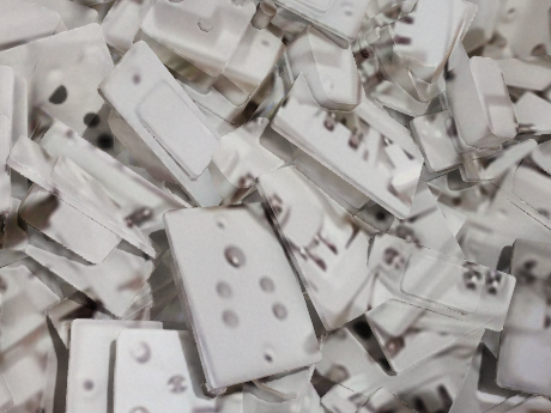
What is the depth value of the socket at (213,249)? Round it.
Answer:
About 0.22 m.
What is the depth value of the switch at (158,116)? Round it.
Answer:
About 0.23 m.
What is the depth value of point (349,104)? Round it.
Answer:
About 0.26 m.
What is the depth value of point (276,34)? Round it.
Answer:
About 0.27 m.
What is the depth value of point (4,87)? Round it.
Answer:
About 0.22 m.
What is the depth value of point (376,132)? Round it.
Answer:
About 0.26 m.
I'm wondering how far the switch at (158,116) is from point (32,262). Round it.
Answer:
About 0.07 m.
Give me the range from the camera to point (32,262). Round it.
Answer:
About 0.25 m.
